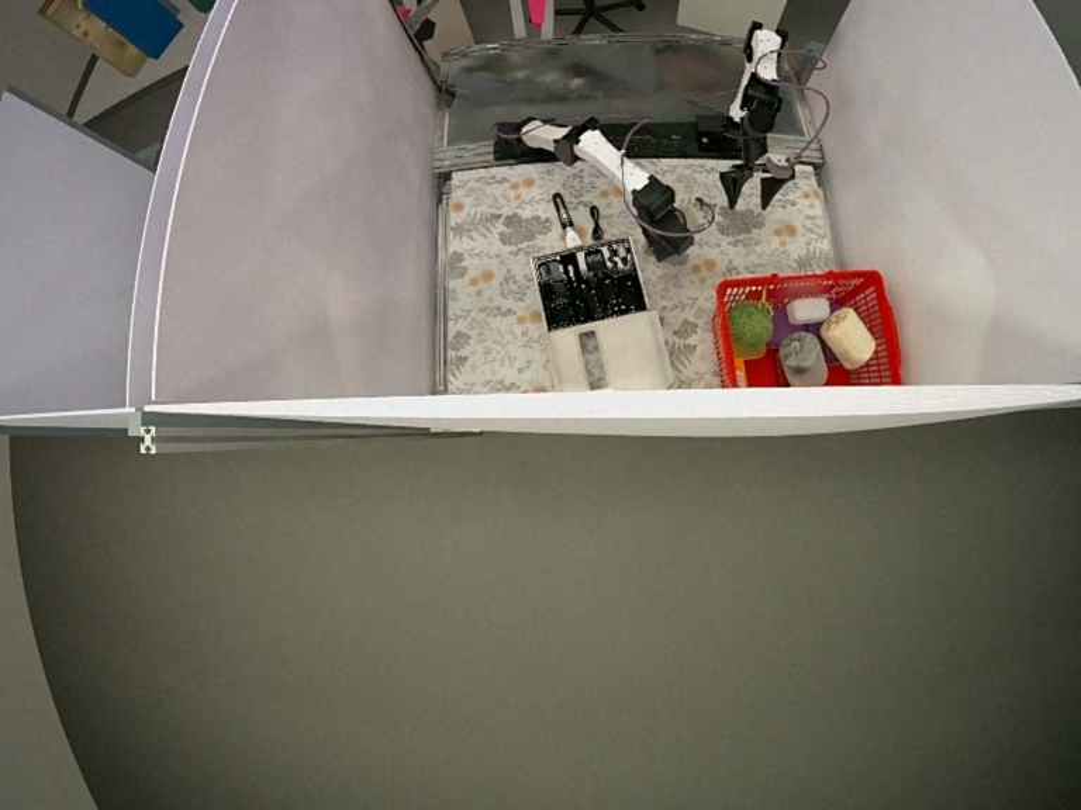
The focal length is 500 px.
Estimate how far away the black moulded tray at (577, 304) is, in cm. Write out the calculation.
True span: about 25.6 cm
Edges: (540, 295), (637, 274)
Span in the image = sqrt((637 - 540)^2 + (295 - 274)^2) = 99 px
Distance = focal length * true span / span in the image = 500 * 25.6 / 99 = 129.3 cm
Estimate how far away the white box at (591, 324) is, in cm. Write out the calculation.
True span: about 28.7 cm
Edges: (543, 335), (657, 311)
Span in the image = sqrt((657 - 543)^2 + (335 - 311)^2) = 116 px
Distance = focal length * true span / span in the image = 500 * 28.7 / 116 = 123.7 cm
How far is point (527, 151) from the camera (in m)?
1.31
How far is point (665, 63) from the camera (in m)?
1.31
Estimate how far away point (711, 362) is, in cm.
125.7
